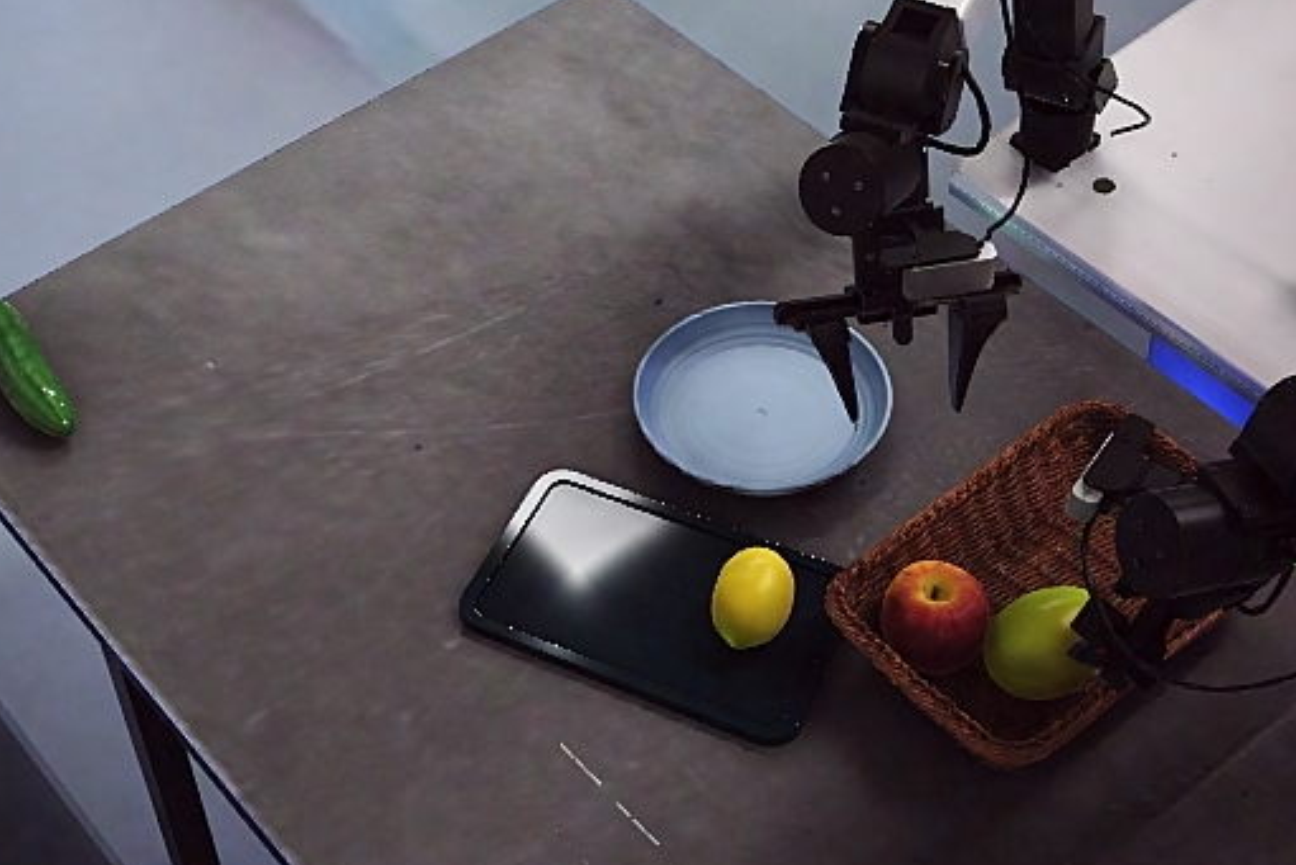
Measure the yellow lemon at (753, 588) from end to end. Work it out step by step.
Actual size ≈ 7.0 cm
Endpoints: (753, 547), (753, 646)
Apparent size = 646 − 547 = 99 px
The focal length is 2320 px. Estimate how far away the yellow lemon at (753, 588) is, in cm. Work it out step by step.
Distance from the camera = focal length × actual size ÷ apparent size = 2320 × 7.0 ÷ 99 = 164.0 cm
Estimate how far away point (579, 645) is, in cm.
166.5
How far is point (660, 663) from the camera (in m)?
1.649
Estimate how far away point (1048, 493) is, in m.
1.699
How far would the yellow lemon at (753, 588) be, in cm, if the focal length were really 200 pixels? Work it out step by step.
Distance from the camera = focal length × actual size ÷ apparent size = 200 × 7.0 ÷ 99 = 14.1 cm
